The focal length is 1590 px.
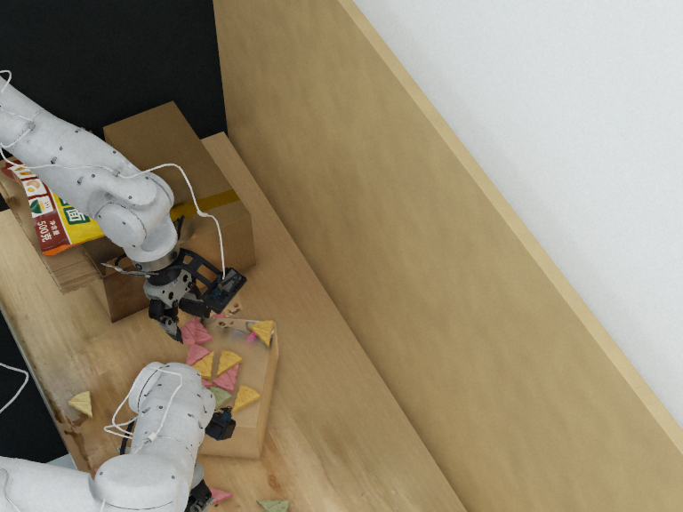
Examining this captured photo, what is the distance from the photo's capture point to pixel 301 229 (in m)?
2.72

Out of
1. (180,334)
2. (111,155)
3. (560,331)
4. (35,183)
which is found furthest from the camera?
(35,183)

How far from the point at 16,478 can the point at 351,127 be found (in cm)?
72.4

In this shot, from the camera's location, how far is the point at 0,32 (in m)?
2.58

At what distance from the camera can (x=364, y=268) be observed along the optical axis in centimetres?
245.1

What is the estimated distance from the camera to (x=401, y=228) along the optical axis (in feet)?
7.26

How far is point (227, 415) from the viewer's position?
2312 mm

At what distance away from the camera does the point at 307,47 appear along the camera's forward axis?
231.4 cm

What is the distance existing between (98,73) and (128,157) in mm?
155

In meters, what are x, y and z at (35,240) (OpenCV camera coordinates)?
(-0.506, -0.026, 2.619)

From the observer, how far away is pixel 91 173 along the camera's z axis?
2270 millimetres

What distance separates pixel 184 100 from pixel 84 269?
1.436 ft

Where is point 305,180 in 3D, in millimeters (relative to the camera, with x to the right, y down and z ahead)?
(-59, -122, 2580)

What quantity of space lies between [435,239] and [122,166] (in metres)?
0.49

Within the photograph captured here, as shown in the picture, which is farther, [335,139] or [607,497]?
[335,139]

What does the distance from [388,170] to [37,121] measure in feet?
1.72

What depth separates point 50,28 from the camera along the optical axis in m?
2.62

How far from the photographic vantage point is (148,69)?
277.7cm

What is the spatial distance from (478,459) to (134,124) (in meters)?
0.92

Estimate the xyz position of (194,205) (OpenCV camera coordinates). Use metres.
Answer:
(-0.246, -0.084, 2.648)

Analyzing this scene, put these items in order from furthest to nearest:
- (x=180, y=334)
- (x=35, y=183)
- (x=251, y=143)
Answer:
(x=251, y=143) > (x=35, y=183) > (x=180, y=334)

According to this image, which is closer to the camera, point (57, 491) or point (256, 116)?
point (57, 491)

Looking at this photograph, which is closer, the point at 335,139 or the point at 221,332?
the point at 335,139
